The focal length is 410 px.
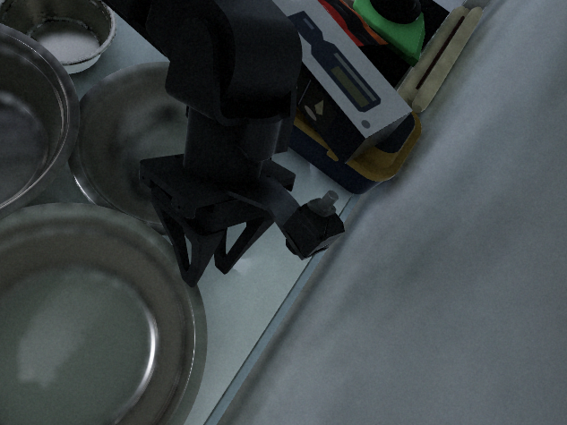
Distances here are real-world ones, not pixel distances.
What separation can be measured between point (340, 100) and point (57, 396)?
1.295 feet

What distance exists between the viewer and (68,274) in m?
0.412

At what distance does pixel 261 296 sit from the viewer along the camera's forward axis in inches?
18.10

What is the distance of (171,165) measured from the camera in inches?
11.31

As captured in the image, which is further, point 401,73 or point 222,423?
point 401,73

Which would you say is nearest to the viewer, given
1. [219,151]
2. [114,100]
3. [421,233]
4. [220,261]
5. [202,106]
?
[202,106]

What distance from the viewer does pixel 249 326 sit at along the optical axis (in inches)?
17.48

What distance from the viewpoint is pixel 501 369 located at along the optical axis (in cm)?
13.2

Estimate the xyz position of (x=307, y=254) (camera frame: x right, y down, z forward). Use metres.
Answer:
(0.014, 0.025, 0.244)

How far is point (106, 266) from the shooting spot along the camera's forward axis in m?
0.418

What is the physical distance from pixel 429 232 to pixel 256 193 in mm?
116

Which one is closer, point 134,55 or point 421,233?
point 421,233

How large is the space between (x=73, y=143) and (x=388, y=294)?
1.069 feet

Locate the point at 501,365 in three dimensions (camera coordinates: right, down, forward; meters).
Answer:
(0.069, 0.048, 0.134)

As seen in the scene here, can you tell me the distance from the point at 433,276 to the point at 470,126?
0.185 m

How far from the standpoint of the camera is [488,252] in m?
0.187

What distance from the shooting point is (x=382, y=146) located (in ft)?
1.615
